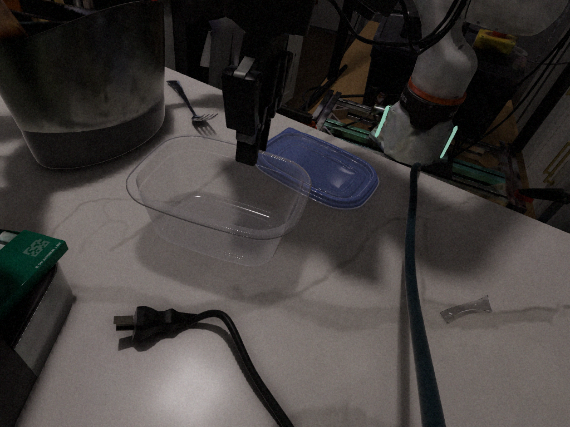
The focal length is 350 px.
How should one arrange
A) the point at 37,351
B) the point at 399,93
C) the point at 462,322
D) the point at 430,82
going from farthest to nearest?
the point at 399,93
the point at 430,82
the point at 462,322
the point at 37,351

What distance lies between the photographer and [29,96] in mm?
324

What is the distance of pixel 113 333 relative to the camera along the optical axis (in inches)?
10.63

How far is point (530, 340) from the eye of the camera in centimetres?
32.1

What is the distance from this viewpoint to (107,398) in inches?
9.37

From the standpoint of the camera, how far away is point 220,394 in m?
0.250

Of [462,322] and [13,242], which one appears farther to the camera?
[462,322]

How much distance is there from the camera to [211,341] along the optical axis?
10.91 inches

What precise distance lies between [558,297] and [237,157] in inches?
14.22

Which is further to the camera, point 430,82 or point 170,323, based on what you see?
point 430,82

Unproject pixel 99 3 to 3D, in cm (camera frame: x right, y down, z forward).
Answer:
(-22.2, -25.1, 42.0)

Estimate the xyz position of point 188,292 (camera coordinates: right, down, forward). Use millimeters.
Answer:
(-83, 68, 305)

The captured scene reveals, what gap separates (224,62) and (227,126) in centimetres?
111.4

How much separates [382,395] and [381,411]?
0.039 feet

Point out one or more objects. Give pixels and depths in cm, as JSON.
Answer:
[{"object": "utensil holder", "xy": [55, 75], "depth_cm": 32.0}, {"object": "black power cord", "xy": [155, 320], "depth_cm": 26.4}, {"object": "dark blue power cable", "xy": [424, 377], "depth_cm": 15.7}, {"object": "clear plastic container", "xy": [220, 193], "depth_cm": 39.1}]

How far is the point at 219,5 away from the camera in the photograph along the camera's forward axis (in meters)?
1.227

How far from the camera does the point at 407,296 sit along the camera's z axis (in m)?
0.247

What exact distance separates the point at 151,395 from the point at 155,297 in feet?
0.257
